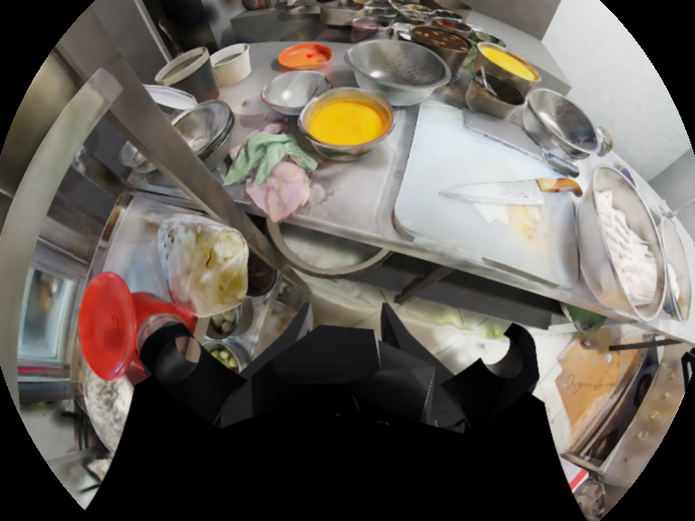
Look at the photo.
Does the camera see the point at (240, 409) from a shorter distance than the white cutting board at (475, 231)? Return JSON.
Answer:
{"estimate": true}
What's the depth to the perforated metal bowl at (399, 72)? (in inches) Return JSON.
Answer:
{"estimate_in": 20.2}
Give me the depth of the point at (434, 130). (in inches) Return JSON.
Answer:
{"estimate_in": 17.0}
Where along the depth axis is the point at (195, 484), counting from the camera? (in inches) Return JSON.
Answer:
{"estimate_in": 0.4}
Where along the depth axis is the point at (445, 413), counting from the camera? (in inches) Return JSON.
Answer:
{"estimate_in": 2.5}
Does the camera see the point at (559, 217) from a shorter distance than the point at (109, 371)? Return JSON.
Answer:
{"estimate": false}
